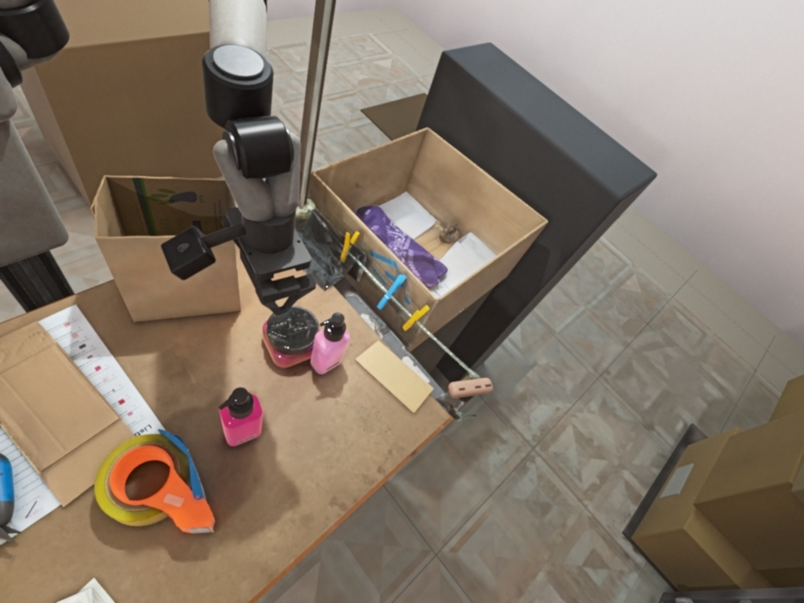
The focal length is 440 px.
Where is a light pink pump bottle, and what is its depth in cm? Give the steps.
Pixel: (326, 357)
Edge pixels: (312, 348), (344, 353)
Apparent size = √((344 - 312)² + (353 - 348)²) = 32 px
Real size ≈ 5.9 cm
Depth = focal length × real size / apparent size = 440 × 5.9 / 32 = 81.1 cm
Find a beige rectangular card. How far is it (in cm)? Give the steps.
Pixel: (375, 360)
Edge pixels: (365, 350), (423, 401)
Apparent size = √((423 - 365)² + (401 - 350)²) = 77 px
Real size ≈ 14.8 cm
Depth = focal length × real size / apparent size = 440 × 14.8 / 77 = 84.6 cm
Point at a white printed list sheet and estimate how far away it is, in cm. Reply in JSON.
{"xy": [65, 330], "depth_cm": 73.8}
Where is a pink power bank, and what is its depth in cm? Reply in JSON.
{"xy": [485, 387], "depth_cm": 84.0}
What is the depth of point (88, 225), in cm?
189.8
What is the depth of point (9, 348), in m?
0.70
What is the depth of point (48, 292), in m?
1.01
